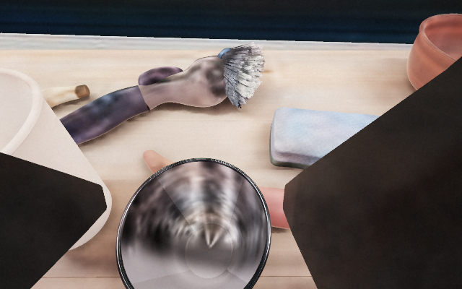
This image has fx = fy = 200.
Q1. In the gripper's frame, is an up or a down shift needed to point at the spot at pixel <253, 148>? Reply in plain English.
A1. For pointing at the spot at pixel <253, 148>, the required vertical shift in the gripper's own frame is down.

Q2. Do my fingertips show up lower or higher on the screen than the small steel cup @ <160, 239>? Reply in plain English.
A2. In the picture, the fingertips appear higher than the small steel cup @ <160, 239>.

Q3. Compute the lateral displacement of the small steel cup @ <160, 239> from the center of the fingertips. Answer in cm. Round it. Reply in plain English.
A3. The arm's lateral step to align the jaws with the small steel cup @ <160, 239> is 3 cm left.

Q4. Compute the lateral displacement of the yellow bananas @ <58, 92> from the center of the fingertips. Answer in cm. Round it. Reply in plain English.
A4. The arm's lateral step to align the jaws with the yellow bananas @ <58, 92> is 19 cm left.

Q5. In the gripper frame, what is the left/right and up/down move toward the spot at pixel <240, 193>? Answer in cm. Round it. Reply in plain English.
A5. The sideways and vertical offset from the gripper's axis to the spot at pixel <240, 193> is 2 cm right and 2 cm down.

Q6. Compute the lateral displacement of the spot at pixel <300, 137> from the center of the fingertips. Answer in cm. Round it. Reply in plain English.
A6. The arm's lateral step to align the jaws with the spot at pixel <300, 137> is 8 cm right.

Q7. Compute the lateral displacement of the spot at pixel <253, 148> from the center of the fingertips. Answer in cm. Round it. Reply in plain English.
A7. The arm's lateral step to align the jaws with the spot at pixel <253, 148> is 4 cm right.

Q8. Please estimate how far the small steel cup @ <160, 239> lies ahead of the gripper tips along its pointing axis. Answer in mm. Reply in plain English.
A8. Ignoring sideways offset, the small steel cup @ <160, 239> is ahead of the fingertips along the tool axis by 24 mm.

